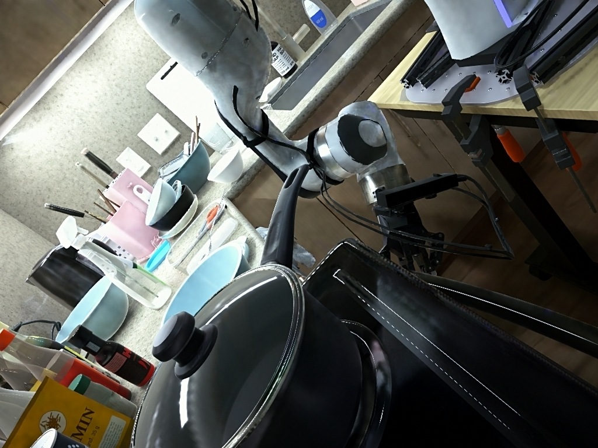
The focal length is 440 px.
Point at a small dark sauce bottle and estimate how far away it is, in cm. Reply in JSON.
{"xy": [131, 368], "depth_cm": 77.9}
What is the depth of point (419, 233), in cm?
77.0
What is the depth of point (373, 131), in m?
0.70
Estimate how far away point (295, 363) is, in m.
0.30
